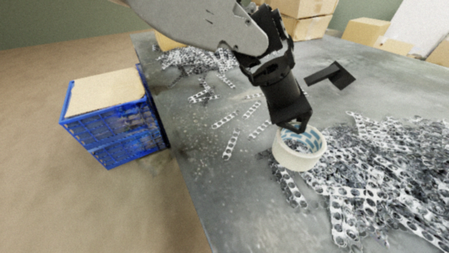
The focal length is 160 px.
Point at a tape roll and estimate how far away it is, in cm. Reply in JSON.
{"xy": [299, 162], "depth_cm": 29.1}
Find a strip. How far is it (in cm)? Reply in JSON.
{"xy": [422, 156], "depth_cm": 31.2}
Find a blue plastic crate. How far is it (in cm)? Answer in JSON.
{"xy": [113, 128], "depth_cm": 120.4}
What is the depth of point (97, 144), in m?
1.21
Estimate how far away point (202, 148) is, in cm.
41.5
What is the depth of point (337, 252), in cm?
25.9
